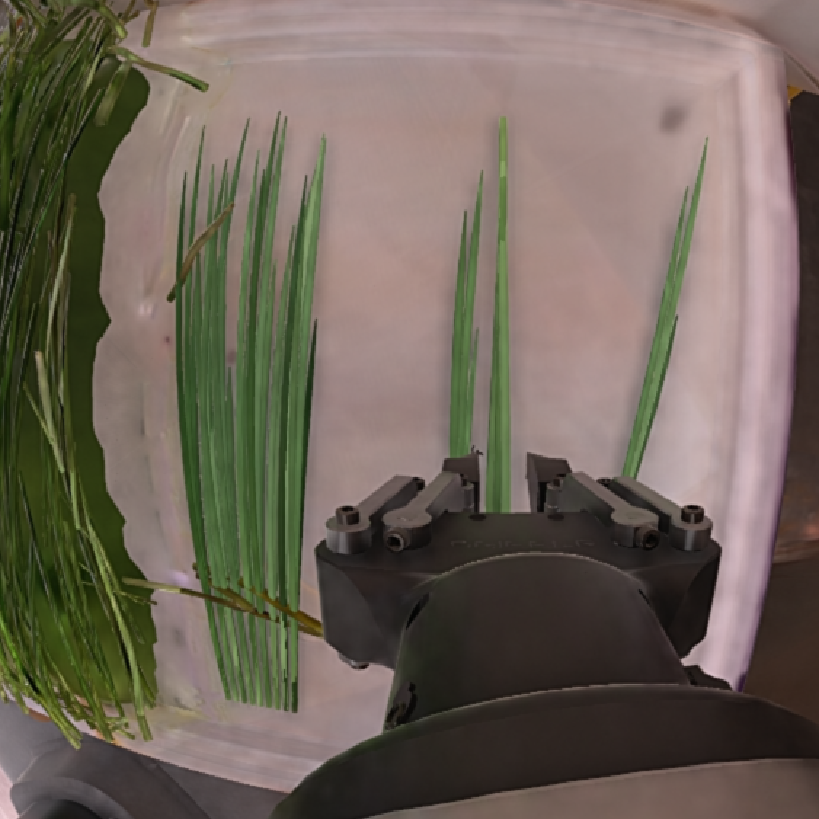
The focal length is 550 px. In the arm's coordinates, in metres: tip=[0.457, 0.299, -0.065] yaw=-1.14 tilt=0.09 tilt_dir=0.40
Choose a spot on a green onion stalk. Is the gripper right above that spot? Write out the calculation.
Green onion stalk: pixel (498, 463)
Going straight down, the gripper lands at: (497, 449)
Offset right in the picture ≈ 0.000 m
Offset up in the picture ≈ -0.007 m
Picture right, in the arm's axes = (cos(yaw), sin(yaw)) = (cos(-1.14), sin(-1.14)) = (0.418, -0.909)
Picture up, in the arm's axes = (-sin(yaw), cos(yaw)) = (0.909, 0.418)
Move = offset right · picture right + offset up · picture up = 0.000 · (0.418, -0.909) + (-0.007) · (0.909, 0.418) = (-0.006, -0.003) m
Goal = tip + move = (0.457, 0.299) + (-0.006, -0.003) = (0.451, 0.296) m
Distance to move = √((-0.006)² + (-0.003)²) = 0.007 m
Lined up (within 0.02 m)? 0.007 < 0.02, so yes
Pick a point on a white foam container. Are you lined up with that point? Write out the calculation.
White foam container: pixel (426, 147)
Going straight down, the gripper lands at: (497, 449)
Offset right in the picture ≈ -0.037 m
Offset up in the picture ≈ 0.145 m
Picture right, in the arm's axes = (cos(yaw), sin(yaw)) = (cos(-1.14), sin(-1.14)) = (0.418, -0.909)
Picture up, in the arm's axes = (-sin(yaw), cos(yaw)) = (0.909, 0.418)
Move = offset right · picture right + offset up · picture up = -0.037 · (0.418, -0.909) + 0.145 · (0.909, 0.418) = (0.116, 0.094) m
Goal = tip + move = (0.457, 0.299) + (0.116, 0.094) = (0.573, 0.393) m
Distance to move = √(0.116² + 0.094²) = 0.149 m
Lined up (within 0.02 m)? 0.149 ≥ 0.02, so no
